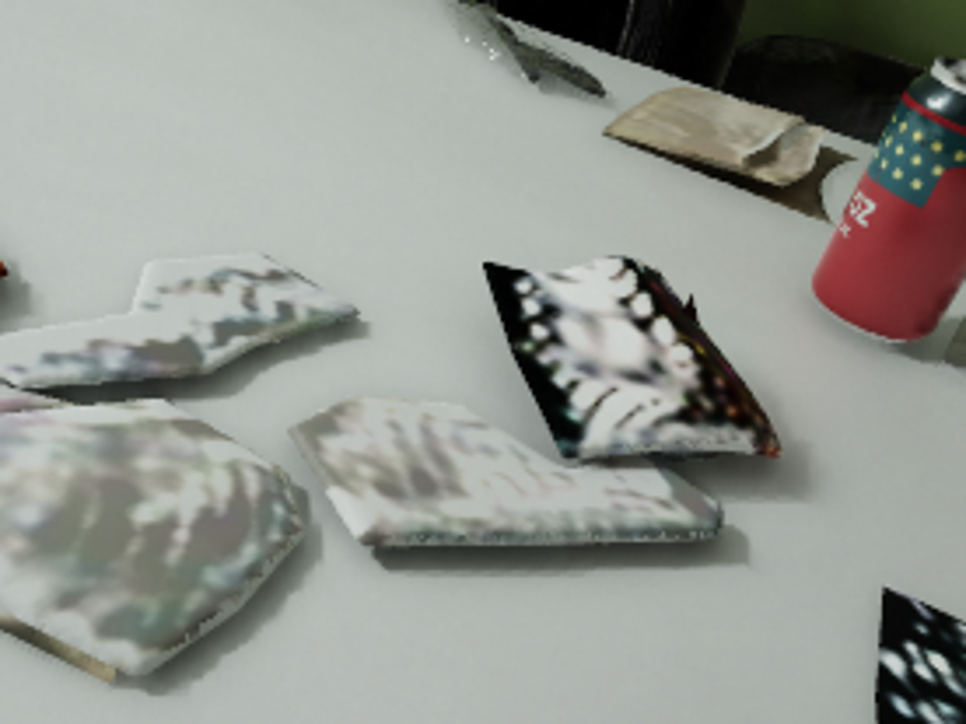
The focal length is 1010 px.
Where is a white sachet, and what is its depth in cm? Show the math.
Pixel: (222, 316)
Edges: (25, 330), (345, 303)
Size in pixels = √((345 - 25)² + (330 - 303)²) = 321 px
Actual size ≈ 11.1 cm
Depth = focal length × actual size / size in pixels = 1010 × 11.1 / 321 = 34.9 cm
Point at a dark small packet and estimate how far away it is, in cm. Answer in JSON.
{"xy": [610, 323], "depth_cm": 38.0}
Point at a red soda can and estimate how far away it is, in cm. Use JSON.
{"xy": [939, 222], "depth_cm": 45.4}
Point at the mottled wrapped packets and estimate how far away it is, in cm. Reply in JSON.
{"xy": [19, 494], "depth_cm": 26.1}
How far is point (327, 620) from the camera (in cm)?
26.5
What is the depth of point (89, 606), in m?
0.240
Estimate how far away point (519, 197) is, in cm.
52.3
